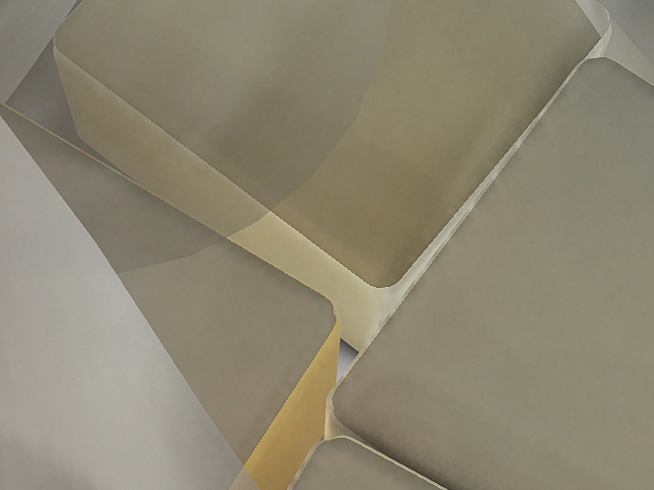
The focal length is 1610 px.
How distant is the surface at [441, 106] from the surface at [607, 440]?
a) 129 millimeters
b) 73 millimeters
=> b
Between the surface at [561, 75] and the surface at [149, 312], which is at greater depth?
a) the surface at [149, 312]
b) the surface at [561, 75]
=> b
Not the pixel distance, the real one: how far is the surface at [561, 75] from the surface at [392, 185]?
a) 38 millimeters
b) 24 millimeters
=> a
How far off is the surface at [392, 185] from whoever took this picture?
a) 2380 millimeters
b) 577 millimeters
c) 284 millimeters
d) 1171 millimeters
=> c
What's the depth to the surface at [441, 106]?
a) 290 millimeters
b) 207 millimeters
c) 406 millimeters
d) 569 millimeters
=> a
